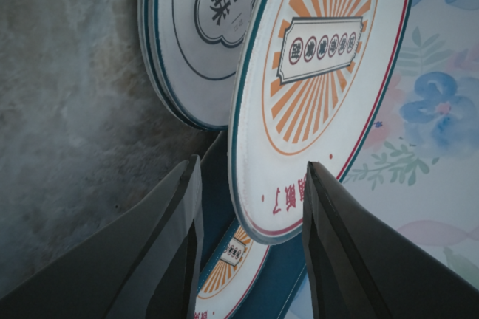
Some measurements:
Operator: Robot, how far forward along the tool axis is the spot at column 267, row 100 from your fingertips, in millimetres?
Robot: The spot at column 267, row 100: 55 millimetres.
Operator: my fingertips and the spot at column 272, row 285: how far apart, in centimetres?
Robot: Around 39.8 centimetres, I'd say.
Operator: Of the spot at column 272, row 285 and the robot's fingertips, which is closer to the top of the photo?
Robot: The robot's fingertips are closer to the top edge than the spot at column 272, row 285.
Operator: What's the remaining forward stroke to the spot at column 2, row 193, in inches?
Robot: Approx. 2.5 inches.
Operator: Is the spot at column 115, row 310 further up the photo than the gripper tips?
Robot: No.
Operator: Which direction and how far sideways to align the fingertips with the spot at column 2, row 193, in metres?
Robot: Should be 0.132 metres to the left.
